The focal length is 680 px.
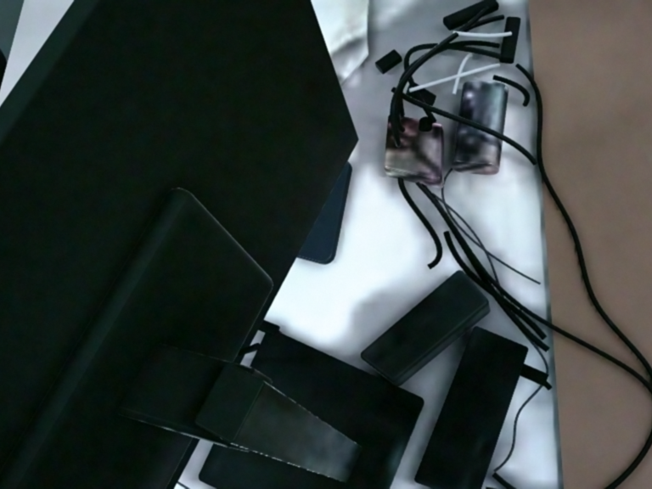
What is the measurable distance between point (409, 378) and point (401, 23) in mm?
432

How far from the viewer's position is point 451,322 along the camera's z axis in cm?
65.5

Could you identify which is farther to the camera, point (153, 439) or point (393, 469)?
point (393, 469)

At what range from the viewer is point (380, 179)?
29.77 inches

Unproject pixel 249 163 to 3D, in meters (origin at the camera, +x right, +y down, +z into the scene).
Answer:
(-0.051, -0.054, 0.456)

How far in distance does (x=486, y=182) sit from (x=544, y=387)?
0.224 metres

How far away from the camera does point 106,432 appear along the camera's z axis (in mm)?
390

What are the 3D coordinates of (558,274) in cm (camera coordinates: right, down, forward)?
(23.0, 3.0, 66.7)

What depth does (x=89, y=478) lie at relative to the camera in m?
0.392

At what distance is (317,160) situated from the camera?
1.813 ft

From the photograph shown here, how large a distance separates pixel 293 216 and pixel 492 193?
0.268m

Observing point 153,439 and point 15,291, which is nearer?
point 15,291

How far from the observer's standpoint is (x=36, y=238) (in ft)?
1.018

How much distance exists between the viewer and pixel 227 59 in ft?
1.280

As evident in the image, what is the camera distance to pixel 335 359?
0.686 meters

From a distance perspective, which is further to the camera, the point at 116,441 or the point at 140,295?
the point at 116,441

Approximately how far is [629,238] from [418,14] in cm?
37.0
